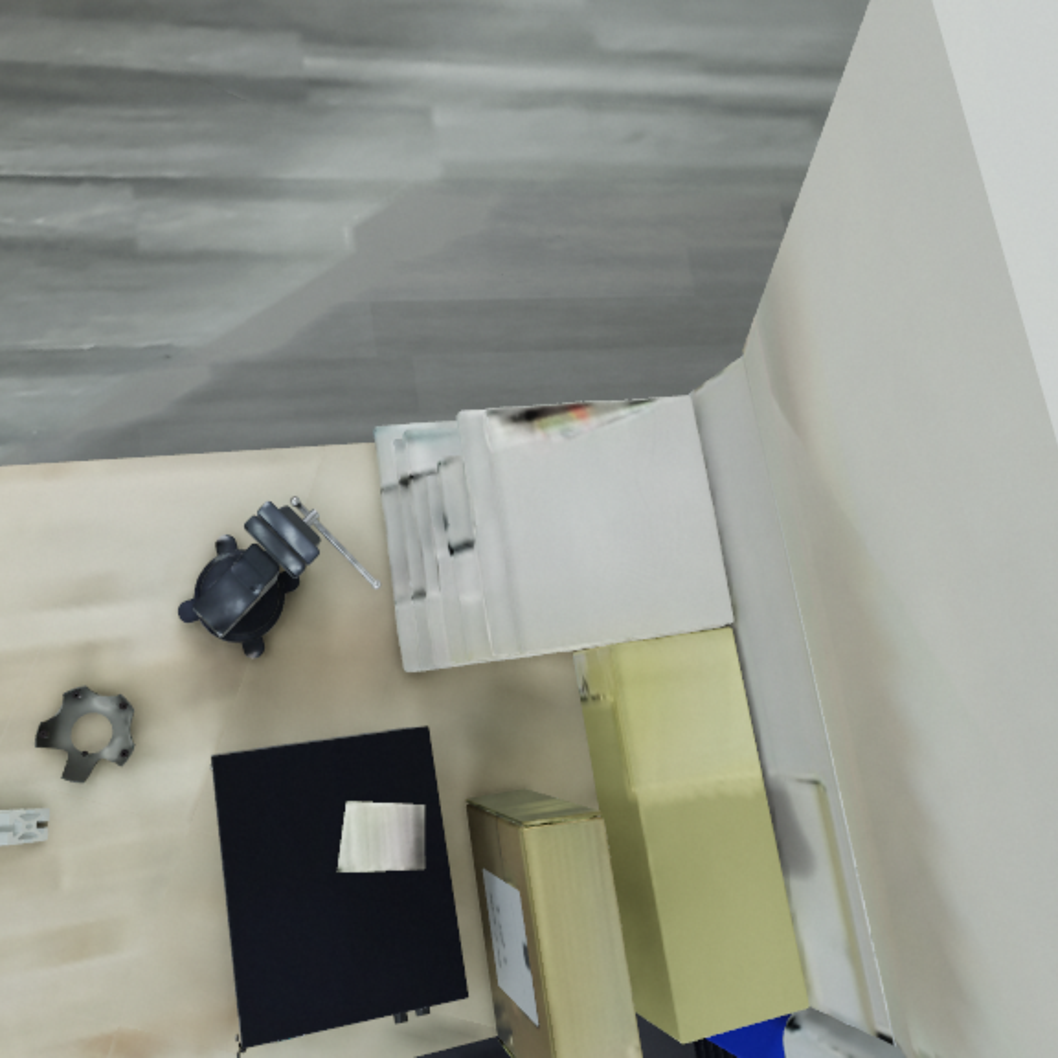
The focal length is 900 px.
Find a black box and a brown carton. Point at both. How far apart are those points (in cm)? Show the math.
Black box: at (342, 904), depth ≈ 101.5 cm
Brown carton: at (551, 996), depth ≈ 95.7 cm
Offset in the image plane ≈ 24.2 cm
Depth offset = 101.5 - 95.7 = 5.8 cm
Straight-line distance = √(offset in the image plane² + depth offset²) = √(24.2² + 5.8²) = 24.9 cm
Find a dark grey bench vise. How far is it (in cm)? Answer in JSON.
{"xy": [237, 608], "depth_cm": 109.4}
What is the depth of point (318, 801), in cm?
103.2
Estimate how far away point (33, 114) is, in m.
2.180
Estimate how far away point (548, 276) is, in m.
2.444
